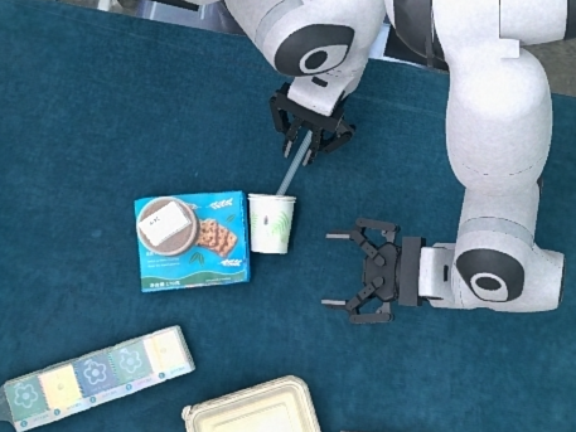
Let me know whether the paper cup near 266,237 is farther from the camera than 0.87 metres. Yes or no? yes
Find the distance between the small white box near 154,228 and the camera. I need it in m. 1.425 metres
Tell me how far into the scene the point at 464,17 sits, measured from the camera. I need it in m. 0.954 metres
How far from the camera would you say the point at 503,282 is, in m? 1.245 metres
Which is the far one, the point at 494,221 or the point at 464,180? the point at 494,221
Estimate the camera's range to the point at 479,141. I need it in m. 0.994 metres
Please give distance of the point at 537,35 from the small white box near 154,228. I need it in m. 0.653 metres
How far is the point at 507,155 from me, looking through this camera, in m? 1.001 metres
